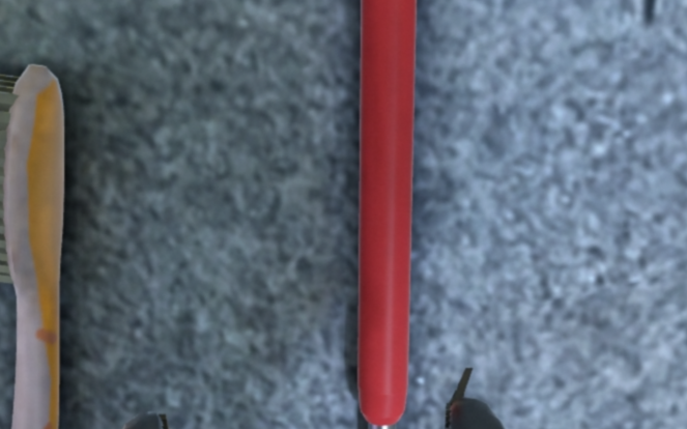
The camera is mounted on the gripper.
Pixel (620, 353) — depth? 131 mm
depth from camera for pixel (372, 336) 125 mm
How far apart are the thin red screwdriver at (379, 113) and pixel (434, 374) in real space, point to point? 38 mm
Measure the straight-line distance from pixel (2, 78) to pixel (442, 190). 55 mm
